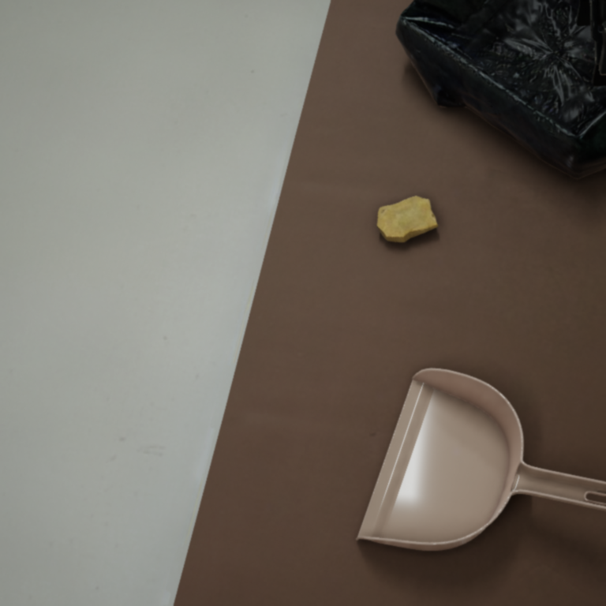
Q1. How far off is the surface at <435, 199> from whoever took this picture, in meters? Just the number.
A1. 1.92

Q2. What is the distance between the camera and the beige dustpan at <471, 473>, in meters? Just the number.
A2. 1.73

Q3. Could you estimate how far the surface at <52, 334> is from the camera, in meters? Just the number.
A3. 1.90

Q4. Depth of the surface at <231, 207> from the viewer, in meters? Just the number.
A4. 1.96

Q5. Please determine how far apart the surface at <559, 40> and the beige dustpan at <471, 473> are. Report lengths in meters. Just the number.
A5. 0.63

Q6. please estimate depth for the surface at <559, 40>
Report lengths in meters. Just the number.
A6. 1.98

